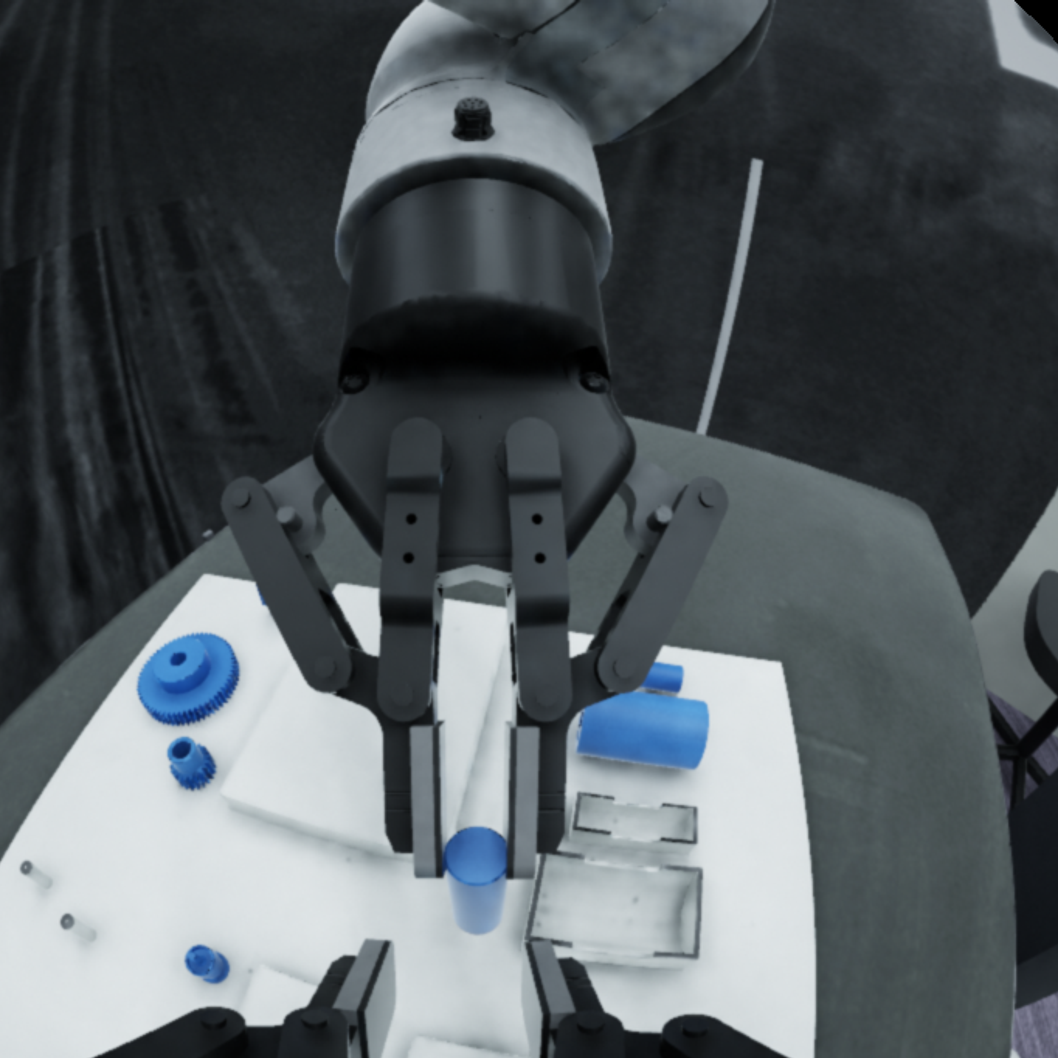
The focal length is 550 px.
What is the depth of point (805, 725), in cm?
26.8
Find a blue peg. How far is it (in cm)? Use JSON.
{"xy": [469, 849], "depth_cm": 12.4}
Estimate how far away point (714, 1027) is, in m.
0.071
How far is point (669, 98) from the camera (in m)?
0.125
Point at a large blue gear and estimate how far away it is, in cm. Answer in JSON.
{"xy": [169, 674], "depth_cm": 26.5}
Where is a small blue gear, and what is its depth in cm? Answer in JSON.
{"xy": [194, 767], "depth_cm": 23.1}
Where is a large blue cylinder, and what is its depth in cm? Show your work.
Pixel: (660, 729)
Edge pixels: (638, 763), (648, 693)
Apparent size = √((648 - 638)² + (763 - 693)²) = 71 px
True size ≈ 3.2 cm
Distance from the camera = focal length · true size / apparent size = 550 · 3.2 / 71 = 24.8 cm
